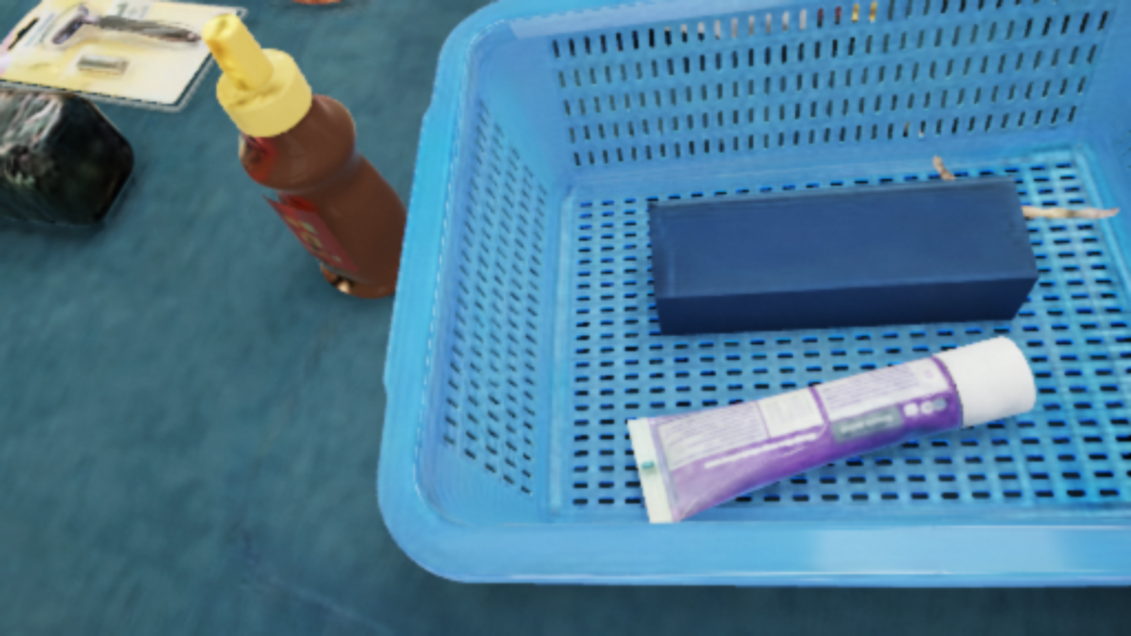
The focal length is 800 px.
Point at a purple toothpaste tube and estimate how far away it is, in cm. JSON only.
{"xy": [789, 431], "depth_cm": 33.1}
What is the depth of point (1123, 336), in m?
0.350
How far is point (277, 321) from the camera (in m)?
0.441
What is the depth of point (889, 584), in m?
0.232
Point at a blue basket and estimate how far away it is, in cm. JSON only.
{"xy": [518, 80], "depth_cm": 39.6}
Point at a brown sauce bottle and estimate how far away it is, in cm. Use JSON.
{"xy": [332, 168], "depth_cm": 35.8}
